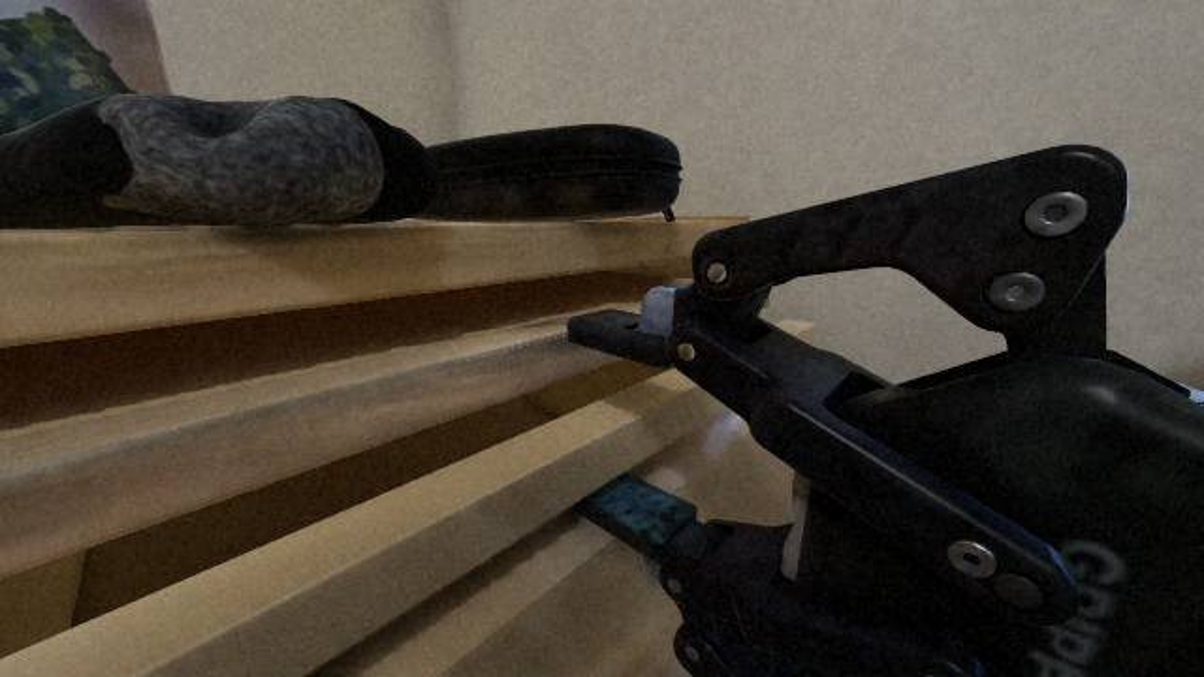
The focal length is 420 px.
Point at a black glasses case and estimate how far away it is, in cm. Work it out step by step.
Location: (623, 187)
Endpoints: (545, 128), (546, 221)
Size in the image = sqrt((546 - 545)**2 + (221 - 128)**2) = 93 px
Real size ~ 3.6 cm
Depth = focal length * real size / size in the image = 420 * 3.6 / 93 = 16.3 cm
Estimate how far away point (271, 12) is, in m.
0.504
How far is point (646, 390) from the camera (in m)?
0.164
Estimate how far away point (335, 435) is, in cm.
10.2
